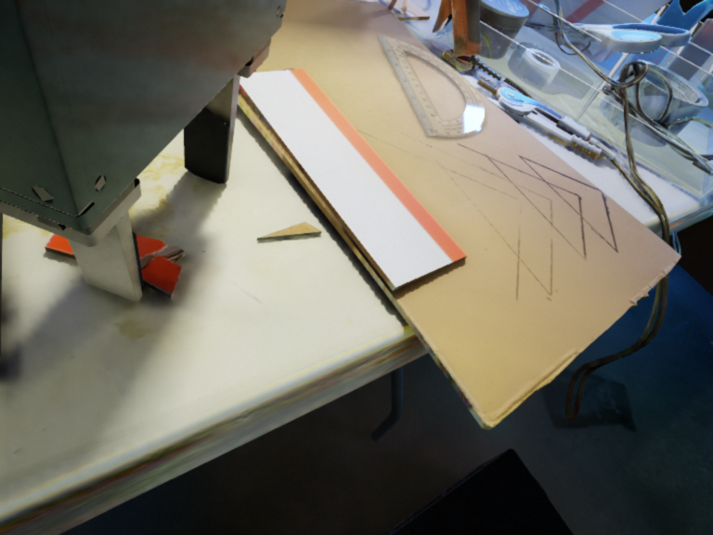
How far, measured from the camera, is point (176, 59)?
0.132 meters

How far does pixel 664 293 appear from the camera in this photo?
40.9cm

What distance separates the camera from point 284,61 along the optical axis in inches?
13.76

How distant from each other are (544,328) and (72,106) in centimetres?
24.2

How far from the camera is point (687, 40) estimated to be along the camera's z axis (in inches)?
17.03

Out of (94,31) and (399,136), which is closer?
(94,31)

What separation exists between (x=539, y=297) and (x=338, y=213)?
13.1 centimetres

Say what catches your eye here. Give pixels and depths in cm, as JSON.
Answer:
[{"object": "clear protractor", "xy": [421, 110], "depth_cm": 36.0}, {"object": "orange glue gun", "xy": [460, 51], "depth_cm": 44.9}, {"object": "drawing compass", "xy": [576, 139], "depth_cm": 41.4}, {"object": "power cord", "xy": [659, 210], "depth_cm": 39.4}, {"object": "white strip", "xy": [391, 244], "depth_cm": 25.4}]

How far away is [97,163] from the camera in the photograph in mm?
114

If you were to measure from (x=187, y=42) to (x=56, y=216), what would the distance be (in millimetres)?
64

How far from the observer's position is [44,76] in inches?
3.39

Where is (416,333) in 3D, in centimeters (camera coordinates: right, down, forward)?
(3.1, 3.5, 23.3)

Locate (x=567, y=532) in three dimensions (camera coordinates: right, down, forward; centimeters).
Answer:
(38.3, 48.0, 80.6)

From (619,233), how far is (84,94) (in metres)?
0.350

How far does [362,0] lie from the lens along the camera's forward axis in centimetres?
48.6

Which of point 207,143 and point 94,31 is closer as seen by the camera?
point 94,31

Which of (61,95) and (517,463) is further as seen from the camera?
(517,463)

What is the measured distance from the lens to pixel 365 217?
0.860 feet
